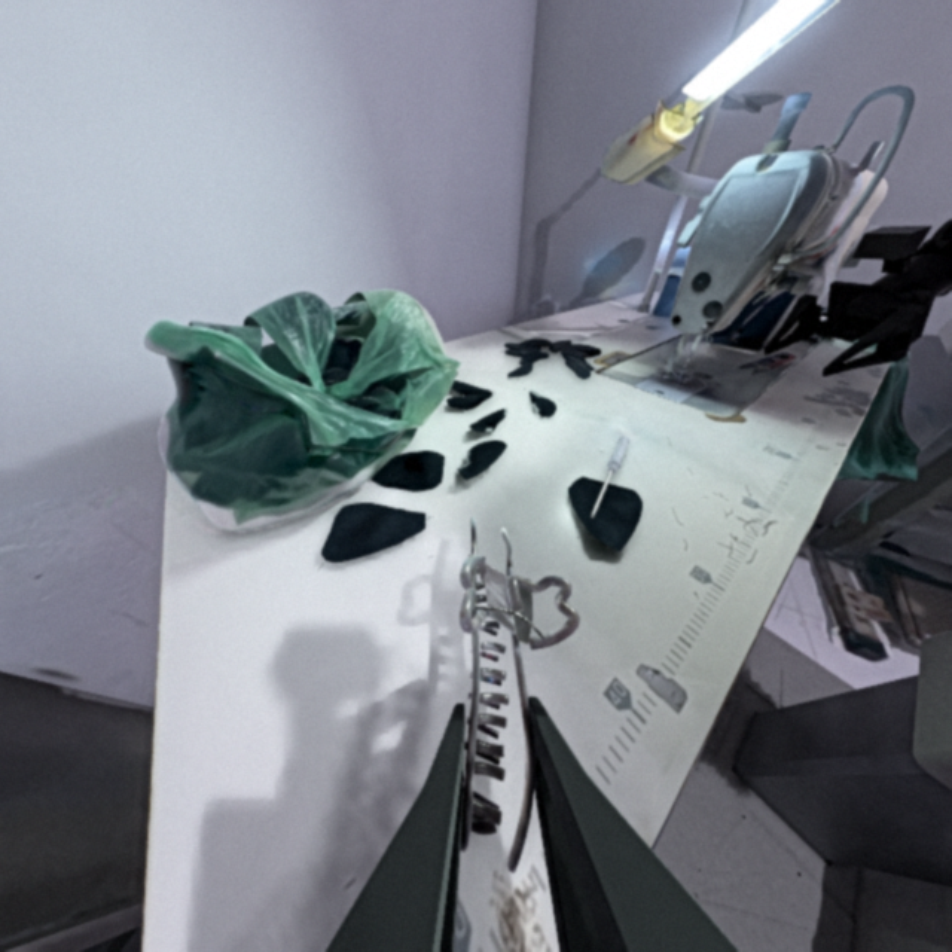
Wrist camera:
[INFO] the green plastic bag seen at [243, 417] alignment move from the gripper axis: left by 6.5 in, then up by 4.2 in
[INFO] forward reach from the jaw tips to the green plastic bag seen at [243, 417]: 4.4 in
